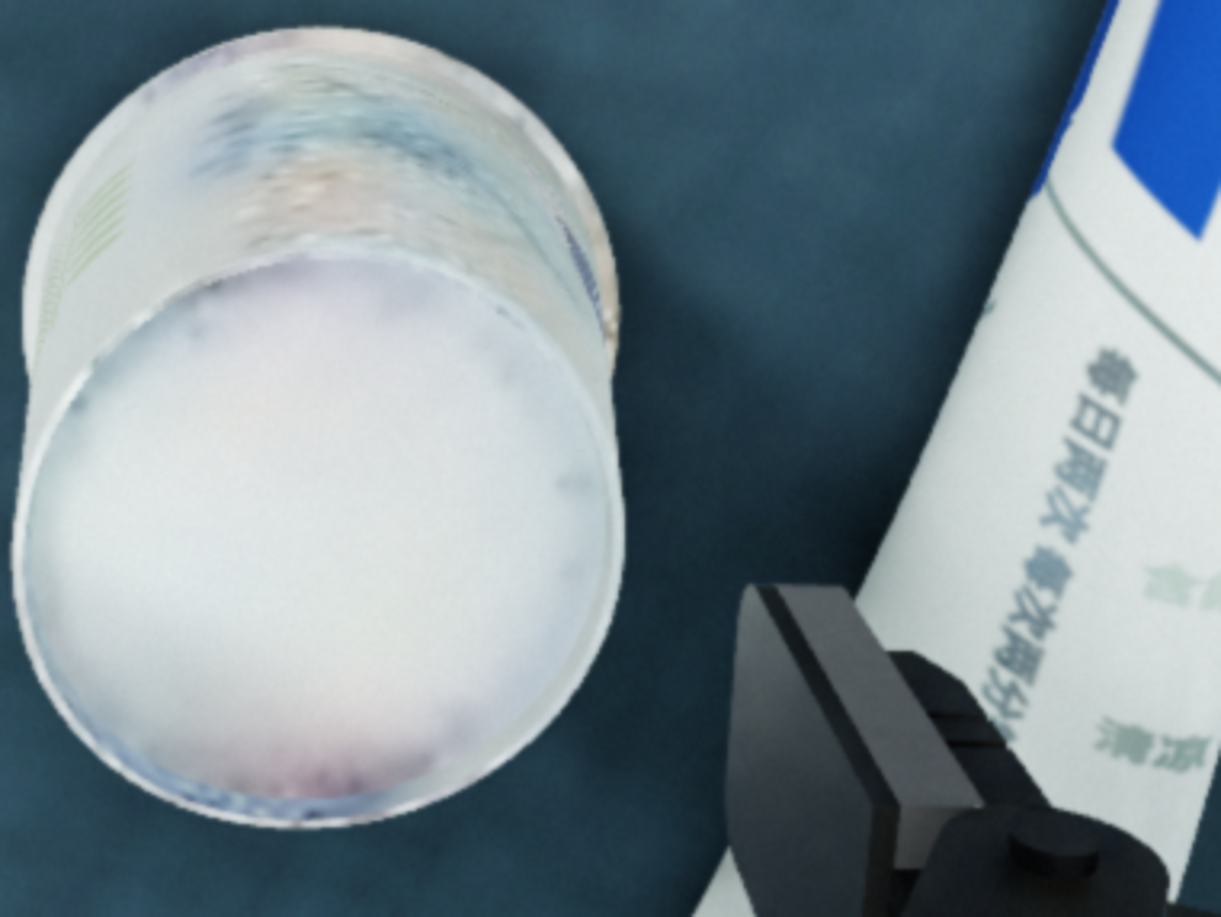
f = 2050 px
Please check if the white paper cup's width goes beyond 0.03 metres. Answer: yep
Estimate depth: the white paper cup. Answer: 0.181 metres
